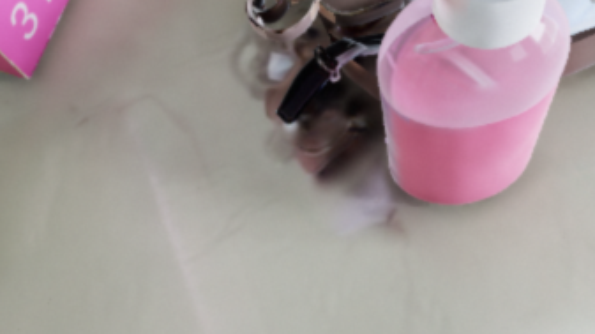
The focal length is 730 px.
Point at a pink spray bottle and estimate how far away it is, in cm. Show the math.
Pixel: (438, 96)
Edges: (381, 96), (552, 98)
Apparent size = √((552 − 381)² + (98 − 96)²) = 171 px
True size ≈ 4.9 cm
Depth = focal length × true size / apparent size = 730 × 4.9 / 171 = 20.9 cm
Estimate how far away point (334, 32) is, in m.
0.291
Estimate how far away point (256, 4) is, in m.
0.288
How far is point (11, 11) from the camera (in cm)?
33.0
